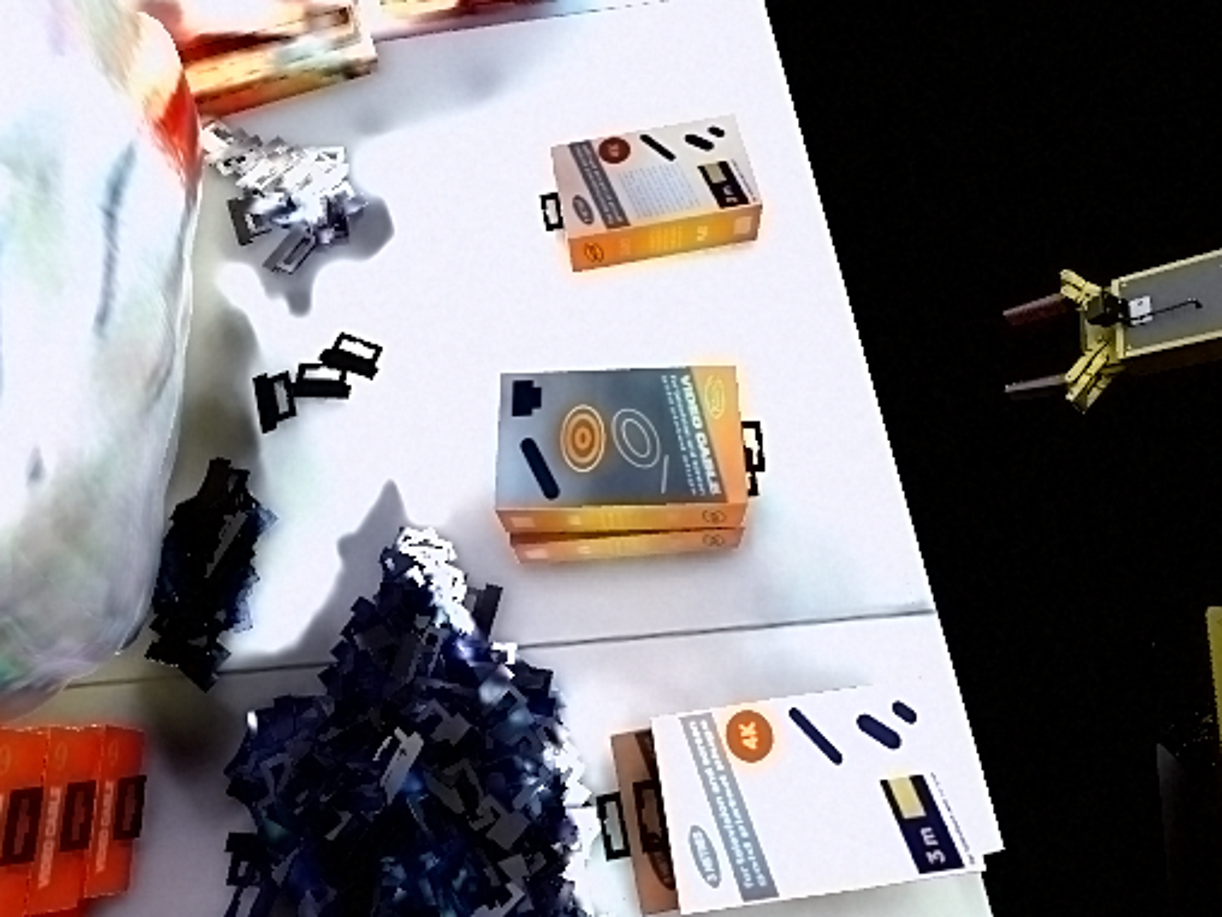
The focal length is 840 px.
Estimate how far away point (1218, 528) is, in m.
1.327
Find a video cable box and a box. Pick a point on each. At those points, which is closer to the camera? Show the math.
Video cable box: at (665, 480), depth ≈ 52.9 cm
Box: at (667, 184), depth ≈ 68.2 cm
Compare the depths: 52.9 < 68.2
Closer: video cable box
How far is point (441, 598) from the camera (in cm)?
58.4
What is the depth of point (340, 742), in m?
0.552
